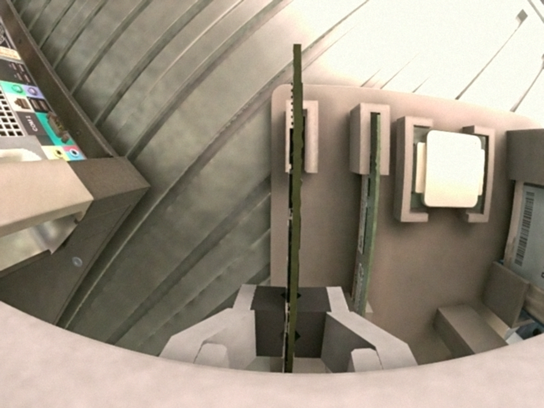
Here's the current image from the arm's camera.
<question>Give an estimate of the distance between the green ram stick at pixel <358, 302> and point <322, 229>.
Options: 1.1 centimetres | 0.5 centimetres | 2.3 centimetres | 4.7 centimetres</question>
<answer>4.7 centimetres</answer>
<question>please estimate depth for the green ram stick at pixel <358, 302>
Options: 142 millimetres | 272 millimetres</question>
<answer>142 millimetres</answer>
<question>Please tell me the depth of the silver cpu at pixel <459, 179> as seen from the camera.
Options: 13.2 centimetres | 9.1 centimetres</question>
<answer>13.2 centimetres</answer>
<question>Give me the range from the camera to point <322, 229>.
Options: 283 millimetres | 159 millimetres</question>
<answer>159 millimetres</answer>
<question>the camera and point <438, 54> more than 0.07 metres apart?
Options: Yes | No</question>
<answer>Yes</answer>
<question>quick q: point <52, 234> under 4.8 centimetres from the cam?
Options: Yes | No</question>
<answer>No</answer>
